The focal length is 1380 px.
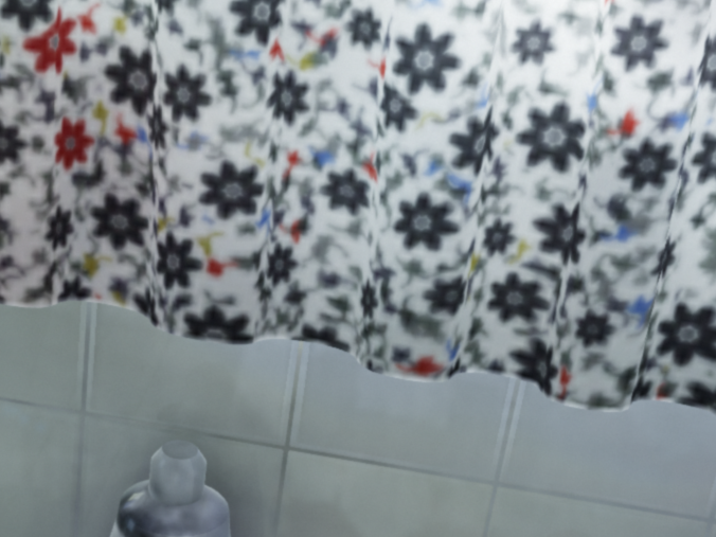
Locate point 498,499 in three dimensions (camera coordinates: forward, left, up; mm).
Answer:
(726, -73, -121)

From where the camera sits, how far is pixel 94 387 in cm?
72.0

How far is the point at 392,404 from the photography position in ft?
2.33

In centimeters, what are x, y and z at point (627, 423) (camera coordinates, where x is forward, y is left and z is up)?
(70.2, -13.5, -7.8)

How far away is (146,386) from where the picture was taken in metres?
0.72

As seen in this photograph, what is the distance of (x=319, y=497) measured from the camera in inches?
28.92

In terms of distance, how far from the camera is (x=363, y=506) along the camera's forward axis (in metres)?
0.73

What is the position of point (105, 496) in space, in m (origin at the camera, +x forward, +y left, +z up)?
(0.746, 0.139, -0.125)

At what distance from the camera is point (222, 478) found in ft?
2.41

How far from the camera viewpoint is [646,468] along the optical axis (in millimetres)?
711

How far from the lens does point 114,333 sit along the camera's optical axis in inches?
27.82

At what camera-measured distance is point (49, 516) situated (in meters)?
0.76
